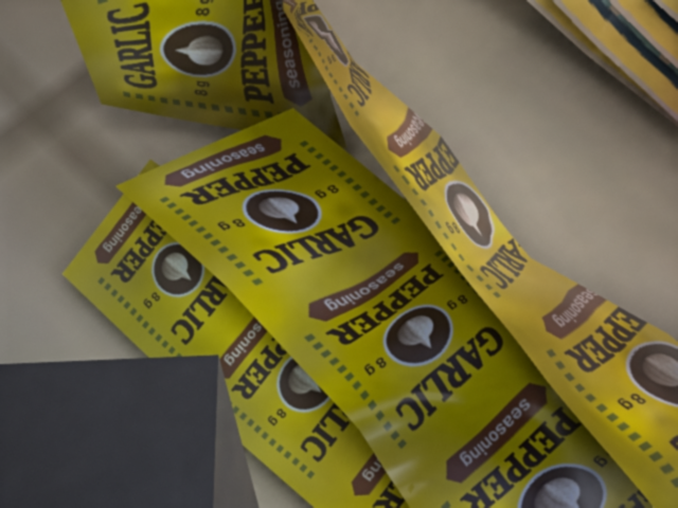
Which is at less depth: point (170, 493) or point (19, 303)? point (170, 493)
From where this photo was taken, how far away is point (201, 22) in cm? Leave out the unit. 52.7
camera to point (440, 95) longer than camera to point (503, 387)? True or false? True
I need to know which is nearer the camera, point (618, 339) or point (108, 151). point (618, 339)
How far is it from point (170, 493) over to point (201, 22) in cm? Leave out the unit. 24.1
